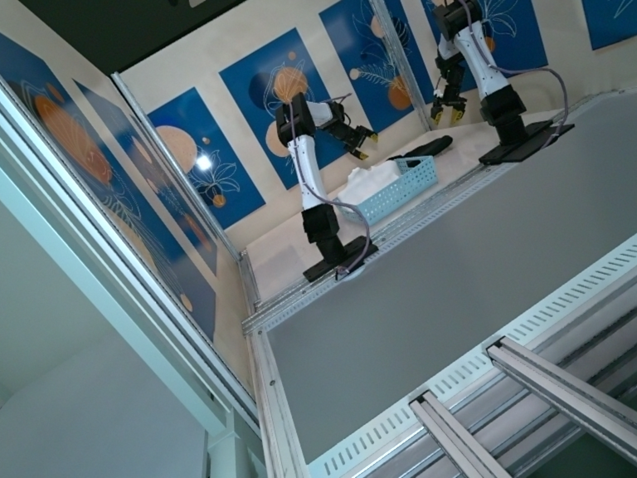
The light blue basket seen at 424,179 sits 101.7 cm from the camera.
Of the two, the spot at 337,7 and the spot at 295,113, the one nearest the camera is the spot at 295,113.
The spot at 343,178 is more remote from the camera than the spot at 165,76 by 35.0 cm.
